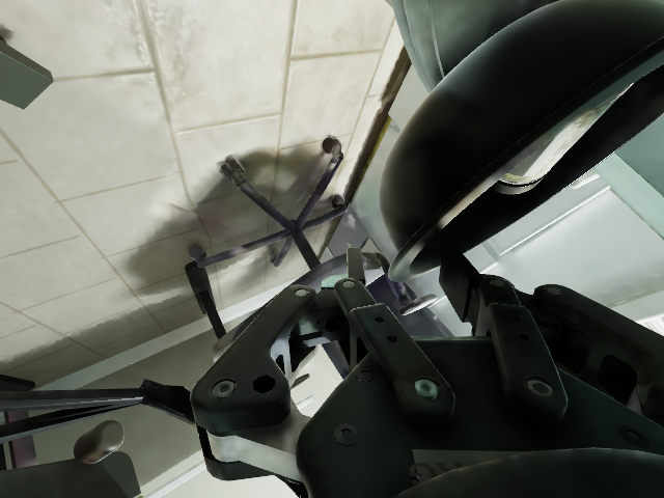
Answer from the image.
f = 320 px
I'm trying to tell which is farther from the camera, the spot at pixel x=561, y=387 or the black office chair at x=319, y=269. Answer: the black office chair at x=319, y=269
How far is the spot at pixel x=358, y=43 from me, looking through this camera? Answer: 85.4 cm
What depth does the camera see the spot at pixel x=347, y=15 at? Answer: 76.9 cm
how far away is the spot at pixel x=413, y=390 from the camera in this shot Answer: 7.1 cm
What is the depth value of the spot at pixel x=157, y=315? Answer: 161.3 cm
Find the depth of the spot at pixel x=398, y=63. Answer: 99.7 cm
